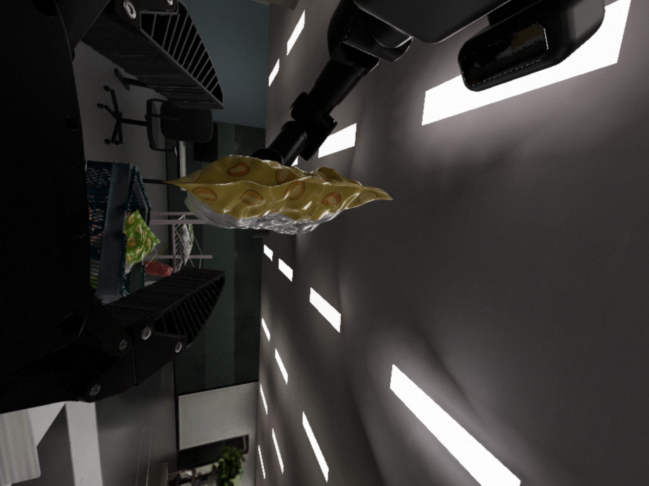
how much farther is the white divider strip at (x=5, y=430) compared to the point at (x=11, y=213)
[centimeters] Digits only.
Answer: 38.5
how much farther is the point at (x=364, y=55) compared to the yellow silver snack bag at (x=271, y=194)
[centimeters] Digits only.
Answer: 37.5
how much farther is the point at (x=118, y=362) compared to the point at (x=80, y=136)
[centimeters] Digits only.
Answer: 3.1
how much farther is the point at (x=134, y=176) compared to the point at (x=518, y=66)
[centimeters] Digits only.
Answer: 24.3
